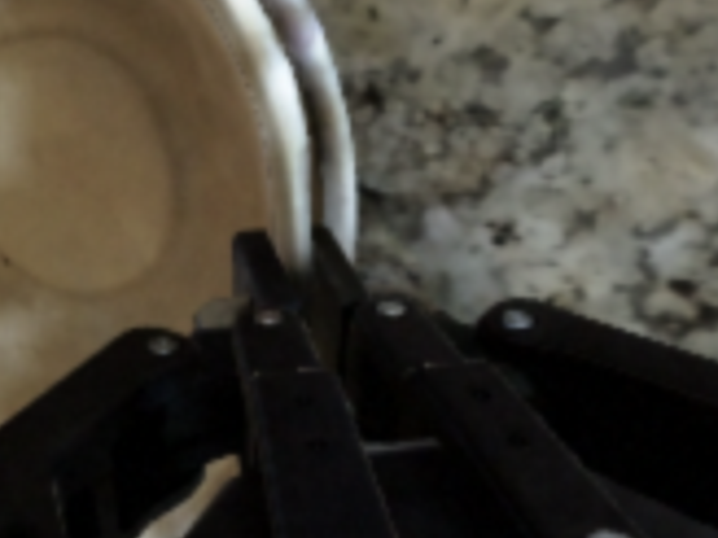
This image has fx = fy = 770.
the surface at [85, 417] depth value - 9.8 cm.
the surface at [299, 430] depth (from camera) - 9.3 cm.
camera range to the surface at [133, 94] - 20.8 cm.
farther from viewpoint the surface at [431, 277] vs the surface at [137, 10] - The surface at [431, 277].
